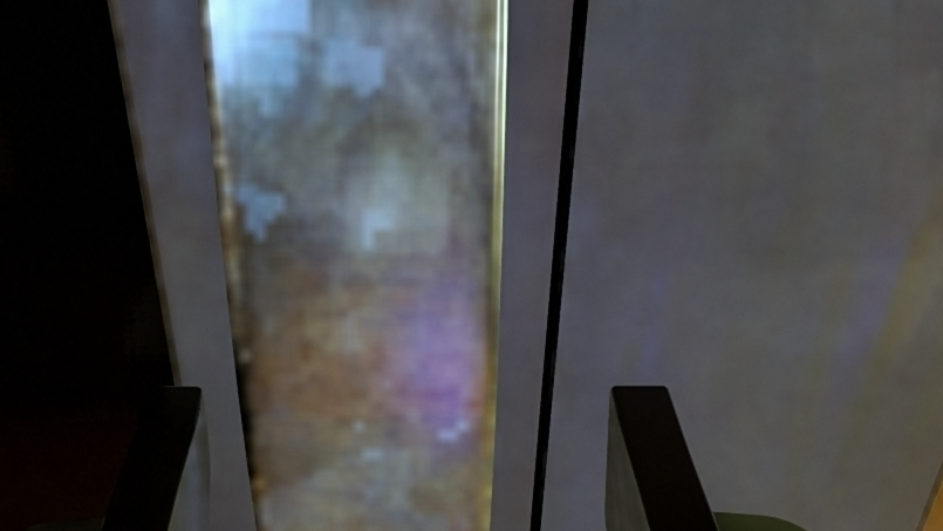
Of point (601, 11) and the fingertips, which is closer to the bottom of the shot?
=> the fingertips
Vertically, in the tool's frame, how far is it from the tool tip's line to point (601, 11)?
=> up 5.4 cm
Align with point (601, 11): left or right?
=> right
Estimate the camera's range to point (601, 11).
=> 18.2 cm
